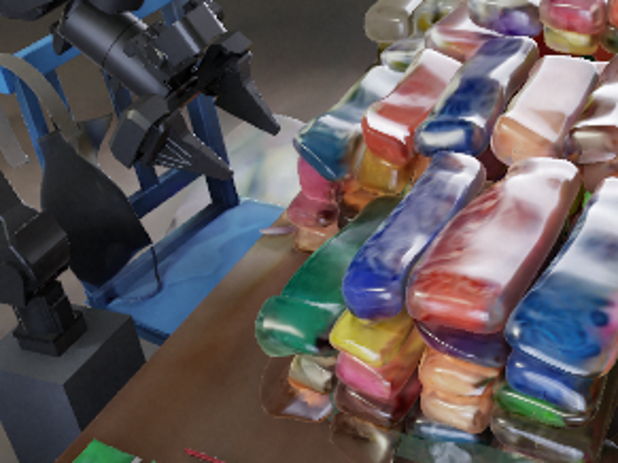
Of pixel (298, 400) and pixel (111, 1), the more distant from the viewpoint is pixel (298, 400).
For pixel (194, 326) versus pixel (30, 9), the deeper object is pixel (194, 326).
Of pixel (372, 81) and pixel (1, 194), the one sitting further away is pixel (372, 81).
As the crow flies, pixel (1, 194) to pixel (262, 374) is 35.7cm.
